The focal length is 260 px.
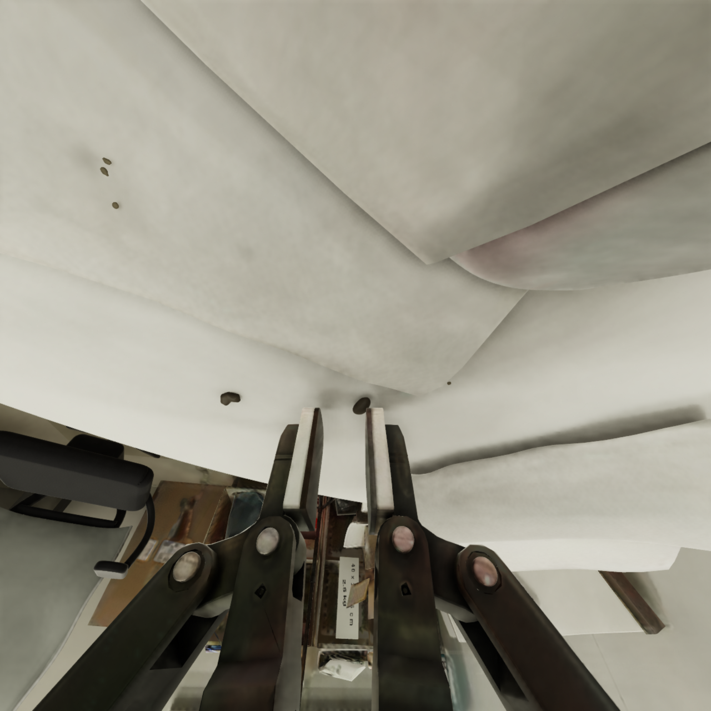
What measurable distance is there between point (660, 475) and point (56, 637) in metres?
1.660

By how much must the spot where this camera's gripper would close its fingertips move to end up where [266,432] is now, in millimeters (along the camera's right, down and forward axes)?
(-40, 12, 24)

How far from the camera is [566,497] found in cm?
11.0

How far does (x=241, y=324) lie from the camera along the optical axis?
0.057 m

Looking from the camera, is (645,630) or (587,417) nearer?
(587,417)

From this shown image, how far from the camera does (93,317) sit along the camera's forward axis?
0.282ft

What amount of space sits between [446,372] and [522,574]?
115.3cm

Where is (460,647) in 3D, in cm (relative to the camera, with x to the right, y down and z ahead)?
(48.9, 136.7, 119.9)

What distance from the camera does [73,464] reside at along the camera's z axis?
0.853 m

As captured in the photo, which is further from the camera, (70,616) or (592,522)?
(70,616)

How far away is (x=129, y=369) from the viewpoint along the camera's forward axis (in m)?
0.102

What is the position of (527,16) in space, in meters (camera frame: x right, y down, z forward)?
(0.012, -0.023, 0.018)

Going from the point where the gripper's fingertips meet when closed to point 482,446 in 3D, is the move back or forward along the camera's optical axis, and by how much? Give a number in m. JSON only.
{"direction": "forward", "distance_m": 0.028}

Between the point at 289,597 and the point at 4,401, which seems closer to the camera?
the point at 289,597

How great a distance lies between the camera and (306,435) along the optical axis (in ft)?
0.288

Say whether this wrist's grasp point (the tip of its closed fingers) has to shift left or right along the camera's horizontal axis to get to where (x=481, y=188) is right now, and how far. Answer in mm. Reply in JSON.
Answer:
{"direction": "right", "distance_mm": 18}

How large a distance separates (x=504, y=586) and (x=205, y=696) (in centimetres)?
6.1

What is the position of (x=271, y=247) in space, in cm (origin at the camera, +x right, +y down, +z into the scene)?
(-1.6, -2.0, 4.7)

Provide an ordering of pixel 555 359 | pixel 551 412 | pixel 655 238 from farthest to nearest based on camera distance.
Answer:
pixel 551 412
pixel 555 359
pixel 655 238

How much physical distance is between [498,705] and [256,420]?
5.255ft

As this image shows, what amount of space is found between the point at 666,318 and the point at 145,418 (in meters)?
0.209

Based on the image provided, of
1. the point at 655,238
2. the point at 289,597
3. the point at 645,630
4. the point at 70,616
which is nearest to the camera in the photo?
the point at 655,238

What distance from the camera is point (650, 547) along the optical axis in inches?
6.25

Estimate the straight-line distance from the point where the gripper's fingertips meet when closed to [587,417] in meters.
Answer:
0.110

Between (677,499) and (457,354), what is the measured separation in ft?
0.367

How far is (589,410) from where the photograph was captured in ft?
0.368

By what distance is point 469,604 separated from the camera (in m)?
0.058
